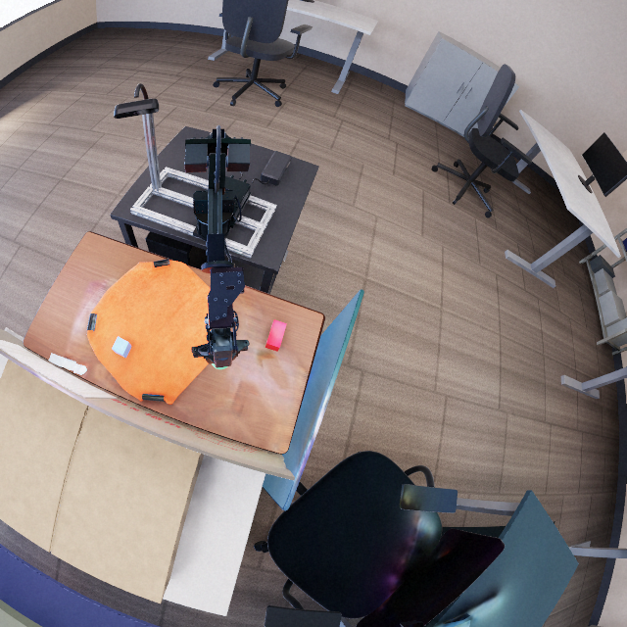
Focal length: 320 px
| depth order point x=193, y=492 vs point x=98, y=426 - farther | Point x=193, y=492. |
| distance camera to the red arch block located at x=274, y=331 | 0.675 meters. |
| point x=308, y=561 camera range | 0.719 meters. |
| farther one between point x=226, y=445 and point x=13, y=307 | Point x=13, y=307. |
